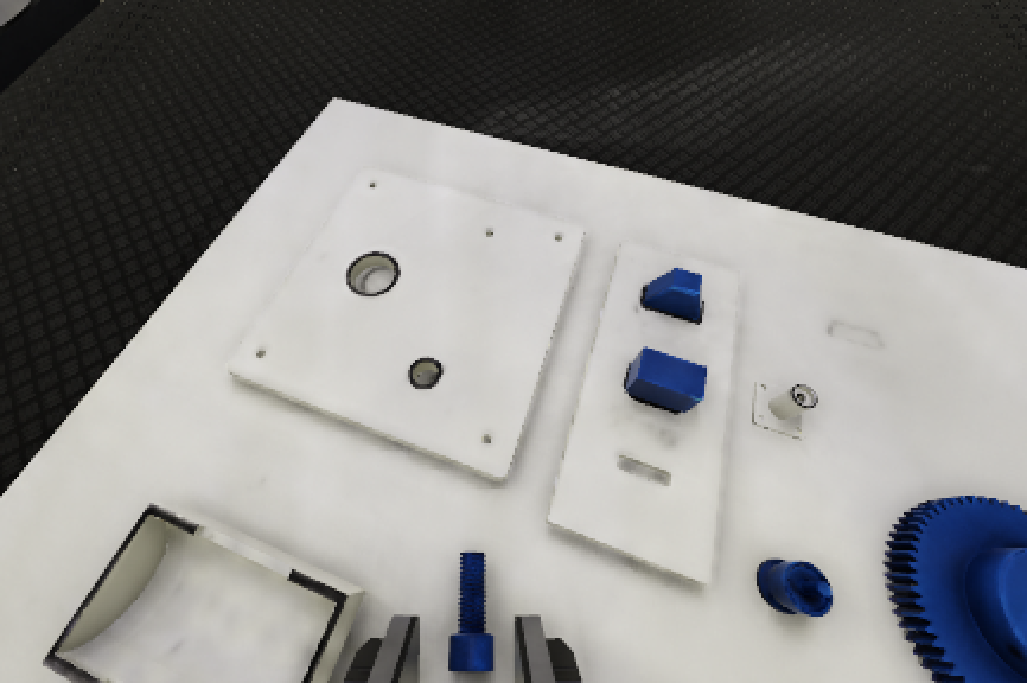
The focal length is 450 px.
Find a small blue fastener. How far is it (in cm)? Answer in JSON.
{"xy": [480, 653], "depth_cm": 12.1}
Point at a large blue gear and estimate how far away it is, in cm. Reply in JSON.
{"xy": [1002, 632], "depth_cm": 11.9}
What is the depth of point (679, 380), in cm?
14.7
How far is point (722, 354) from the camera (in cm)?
16.8
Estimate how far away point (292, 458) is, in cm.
15.8
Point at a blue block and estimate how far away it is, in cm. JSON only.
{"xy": [674, 387], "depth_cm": 14.6}
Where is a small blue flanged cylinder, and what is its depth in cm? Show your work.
Pixel: (807, 591)
Edges: (756, 583), (832, 590)
Apparent span = sqrt((832 - 756)^2 + (590 - 583)^2) = 76 px
True span ≈ 2.1 cm
Depth = focal length * true span / apparent span = 450 * 2.1 / 76 = 12.4 cm
